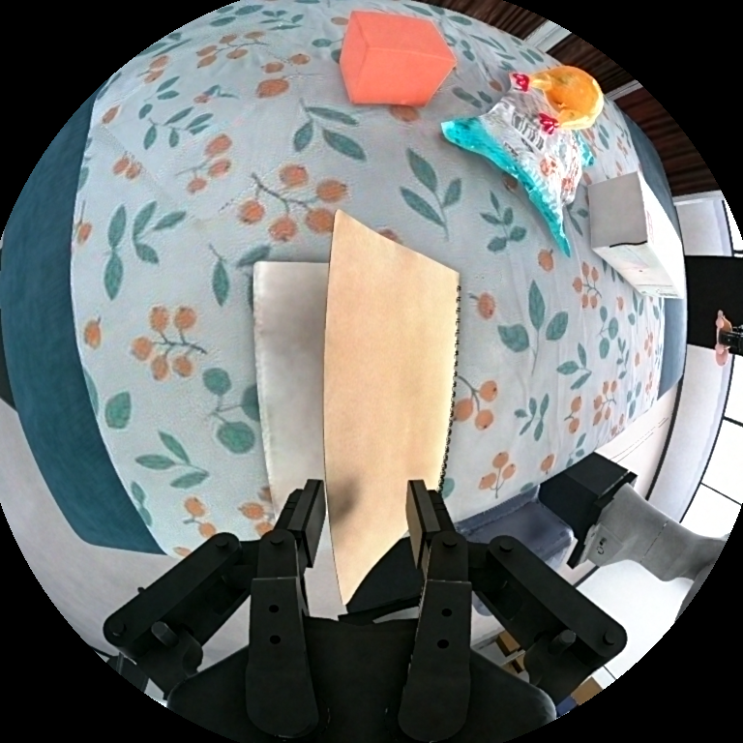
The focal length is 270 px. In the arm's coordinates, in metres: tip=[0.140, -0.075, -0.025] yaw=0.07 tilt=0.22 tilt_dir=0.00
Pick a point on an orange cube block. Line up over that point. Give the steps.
Orange cube block: pixel (393, 65)
Going straight down, the gripper lands at: (360, 489)
Gap right in the picture ≈ 0.029 m
Gap up in the picture ≈ 0.279 m
Picture right, in the arm's axes = (cos(yaw), sin(yaw)) = (cos(0.07), sin(0.07)) = (0.998, 0.070)
Picture up, in the arm's axes = (-sin(yaw), cos(yaw)) = (-0.070, 0.998)
Move = gap right × picture right + gap up × picture up = 0.029 × (0.998, 0.070) + 0.279 × (-0.070, 0.998) = (0.009, 0.280) m
Goal = tip + move = (0.140, -0.075) + (0.009, 0.280) = (0.149, 0.205) m
Length of the move = √(0.009² + 0.280²) = 0.280 m
Lined up to begin with (within 0.02 m)? 0.280 ≥ 0.02, so no
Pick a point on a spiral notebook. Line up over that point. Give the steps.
Spiral notebook: pixel (362, 319)
Going straight down, the gripper lands at: (360, 489)
Gap right in the picture ≈ 0.001 m
Gap up in the picture ≈ 0.080 m
Picture right, in the arm's axes = (cos(yaw), sin(yaw)) = (cos(0.07), sin(0.07)) = (0.998, 0.070)
Picture up, in the arm's axes = (-sin(yaw), cos(yaw)) = (-0.070, 0.998)
Move = gap right × picture right + gap up × picture up = 0.001 × (0.998, 0.070) + 0.080 × (-0.070, 0.998) = (-0.005, 0.080) m
Goal = tip + move = (0.140, -0.075) + (-0.005, 0.080) = (0.135, 0.005) m
Length of the move = √((-0.005)² + 0.080²) = 0.080 m
Lined up to begin with (within 0.02 m)? 0.080 ≥ 0.02, so no
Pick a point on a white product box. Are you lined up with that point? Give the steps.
White product box: pixel (638, 245)
Going straight down, the gripper lands at: (360, 489)
Gap right in the picture ≈ 0.302 m
Gap up in the picture ≈ 0.181 m
Picture right, in the arm's axes = (cos(yaw), sin(yaw)) = (cos(0.07), sin(0.07)) = (0.998, 0.070)
Picture up, in the arm's axes = (-sin(yaw), cos(yaw)) = (-0.070, 0.998)
Move = gap right × picture right + gap up × picture up = 0.302 × (0.998, 0.070) + 0.181 × (-0.070, 0.998) = (0.289, 0.202) m
Goal = tip + move = (0.140, -0.075) + (0.289, 0.202) = (0.429, 0.127) m
Length of the move = √(0.289² + 0.202²) = 0.353 m
Lined up (within 0.02 m)? 0.353 ≥ 0.02, so no
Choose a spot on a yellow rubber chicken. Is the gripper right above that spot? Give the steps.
Yellow rubber chicken: pixel (549, 121)
Going straight down, the gripper lands at: (360, 489)
Gap right in the picture ≈ 0.173 m
Gap up in the picture ≈ 0.274 m
Picture right, in the arm's axes = (cos(yaw), sin(yaw)) = (cos(0.07), sin(0.07)) = (0.998, 0.070)
Picture up, in the arm's axes = (-sin(yaw), cos(yaw)) = (-0.070, 0.998)
Move = gap right × picture right + gap up × picture up = 0.173 × (0.998, 0.070) + 0.274 × (-0.070, 0.998) = (0.153, 0.286) m
Goal = tip + move = (0.140, -0.075) + (0.153, 0.286) = (0.293, 0.211) m
Length of the move = √(0.153² + 0.286²) = 0.324 m
Lined up (within 0.02 m)? 0.324 ≥ 0.02, so no
